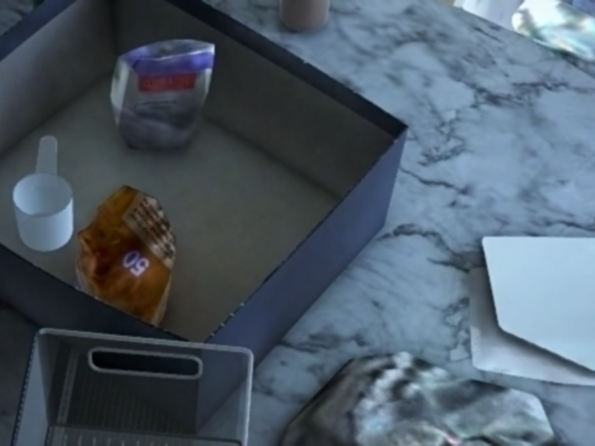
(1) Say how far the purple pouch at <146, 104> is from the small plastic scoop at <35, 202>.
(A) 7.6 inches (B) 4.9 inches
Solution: (B)
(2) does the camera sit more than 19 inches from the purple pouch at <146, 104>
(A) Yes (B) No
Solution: (A)
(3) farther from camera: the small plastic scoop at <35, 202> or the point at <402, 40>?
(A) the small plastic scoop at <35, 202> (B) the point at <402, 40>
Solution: (B)
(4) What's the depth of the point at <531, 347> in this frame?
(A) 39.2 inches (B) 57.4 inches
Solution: (A)
